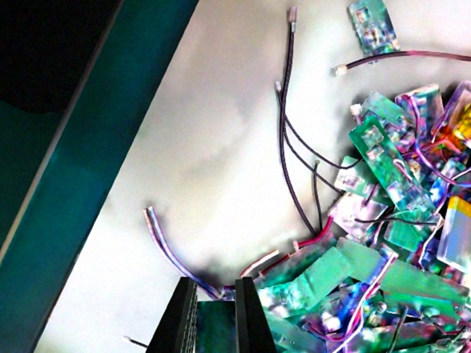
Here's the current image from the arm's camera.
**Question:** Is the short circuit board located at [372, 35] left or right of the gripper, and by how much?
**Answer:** 7.9 centimeters to the right

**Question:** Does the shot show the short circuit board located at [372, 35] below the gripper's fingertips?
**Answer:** No

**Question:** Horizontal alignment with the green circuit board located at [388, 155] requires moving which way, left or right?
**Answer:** Right

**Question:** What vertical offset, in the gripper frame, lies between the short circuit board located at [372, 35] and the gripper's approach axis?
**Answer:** 12.2 centimeters up

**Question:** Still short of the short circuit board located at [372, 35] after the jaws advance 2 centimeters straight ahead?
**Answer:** Yes

